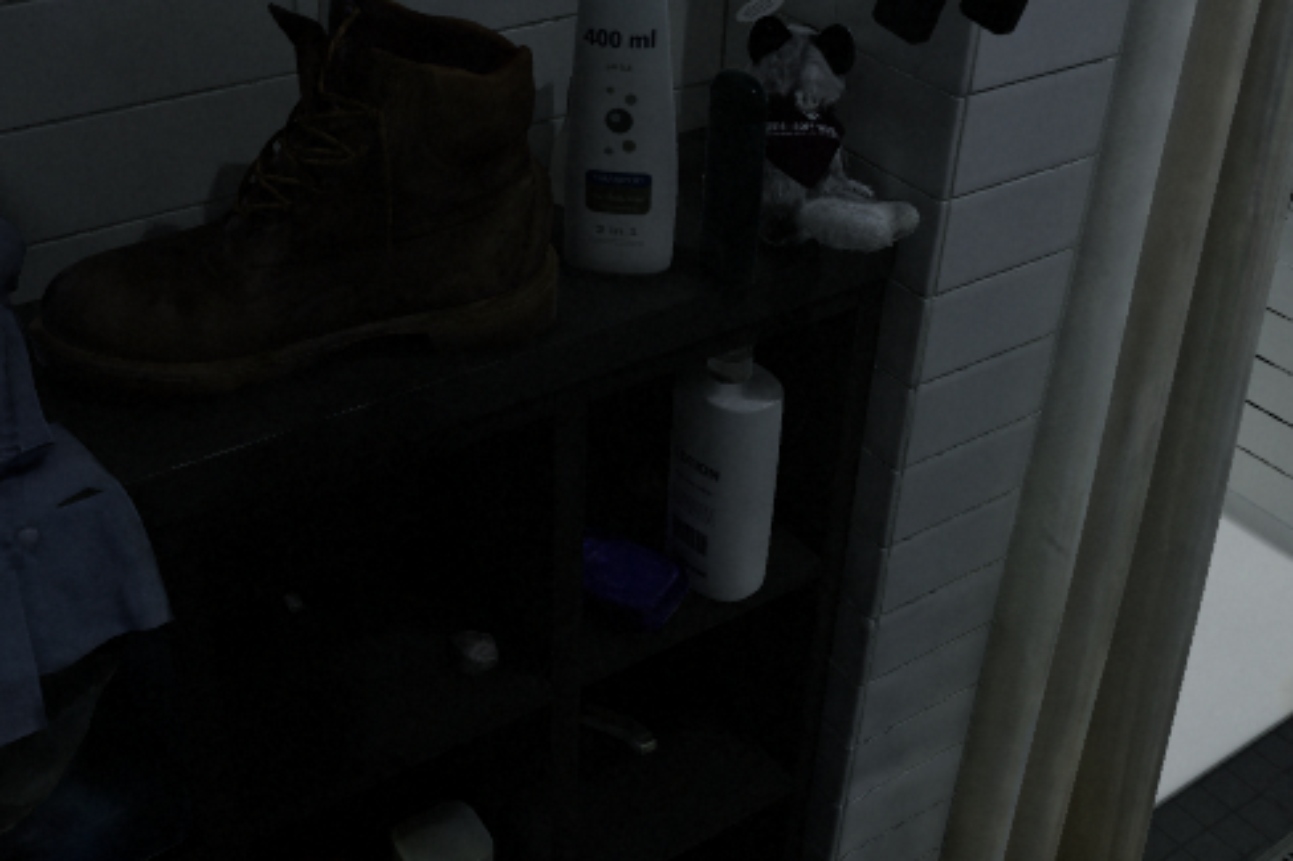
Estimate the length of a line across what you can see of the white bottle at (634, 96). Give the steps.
Actual size ≈ 6.2 cm
Edge pixels: (570, 96), (672, 96)
Size in the image = 672 − 570 = 102 px
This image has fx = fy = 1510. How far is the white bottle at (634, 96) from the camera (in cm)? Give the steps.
Distance from the camera = focal length × actual size ÷ size in the image = 1510 × 6.2 ÷ 102 = 91.8 cm
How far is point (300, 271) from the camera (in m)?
0.83
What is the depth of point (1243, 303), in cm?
120.4
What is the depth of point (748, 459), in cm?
107.4
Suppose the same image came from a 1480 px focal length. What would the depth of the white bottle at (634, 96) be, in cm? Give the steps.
Distance from the camera = focal length × actual size ÷ size in the image = 1480 × 6.2 ÷ 102 = 90.0 cm
